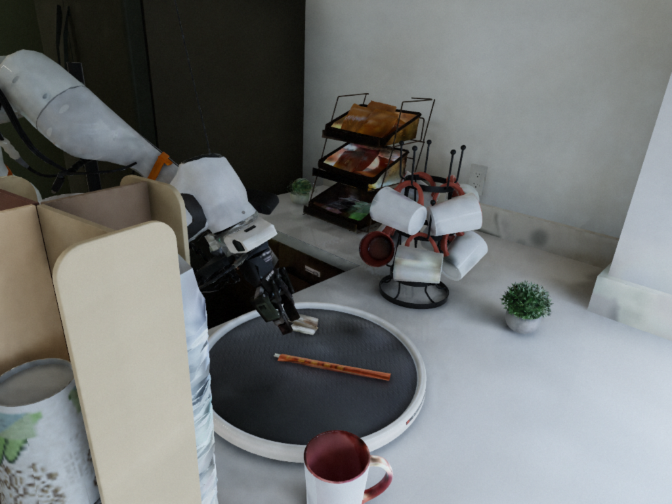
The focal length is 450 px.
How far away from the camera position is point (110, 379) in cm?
34.5

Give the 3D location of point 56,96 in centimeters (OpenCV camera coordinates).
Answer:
(-44.8, -25.0, 72.4)

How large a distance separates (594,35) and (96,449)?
158.9 centimetres

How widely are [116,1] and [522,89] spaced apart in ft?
4.547

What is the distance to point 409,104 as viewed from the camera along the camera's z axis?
6.022 feet

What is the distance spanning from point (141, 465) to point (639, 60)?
154.6 cm

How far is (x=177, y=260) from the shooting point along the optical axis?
14.65 inches

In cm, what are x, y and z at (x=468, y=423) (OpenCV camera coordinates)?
(23.7, 30.5, 80.3)

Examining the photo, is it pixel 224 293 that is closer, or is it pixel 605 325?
pixel 605 325

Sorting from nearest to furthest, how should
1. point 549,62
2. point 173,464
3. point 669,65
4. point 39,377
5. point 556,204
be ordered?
point 39,377 < point 173,464 < point 669,65 < point 549,62 < point 556,204

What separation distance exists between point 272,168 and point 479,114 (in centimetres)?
97.6

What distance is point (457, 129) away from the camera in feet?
5.634

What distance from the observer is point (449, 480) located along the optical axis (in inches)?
27.20

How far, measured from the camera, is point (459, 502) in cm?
65.7

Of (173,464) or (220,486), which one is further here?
(220,486)

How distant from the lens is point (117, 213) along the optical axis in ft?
1.421

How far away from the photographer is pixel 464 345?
1026mm
